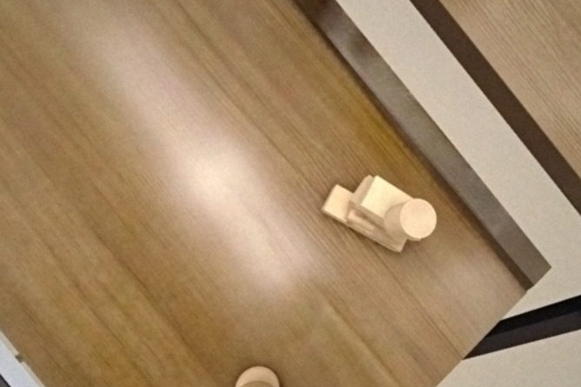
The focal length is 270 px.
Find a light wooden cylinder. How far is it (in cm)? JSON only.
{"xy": [421, 214], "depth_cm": 19.9}
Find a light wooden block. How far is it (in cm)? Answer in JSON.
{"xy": [375, 228], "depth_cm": 25.5}
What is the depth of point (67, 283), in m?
0.243
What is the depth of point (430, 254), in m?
0.290
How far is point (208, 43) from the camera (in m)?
0.279
